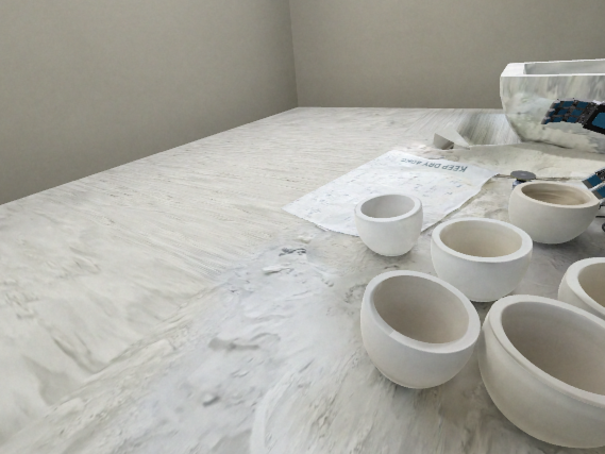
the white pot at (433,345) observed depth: 51 cm
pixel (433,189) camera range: 139 cm
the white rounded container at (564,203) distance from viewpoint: 101 cm
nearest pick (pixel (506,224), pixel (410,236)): pixel (506,224)
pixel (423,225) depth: 113 cm
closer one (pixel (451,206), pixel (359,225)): pixel (359,225)
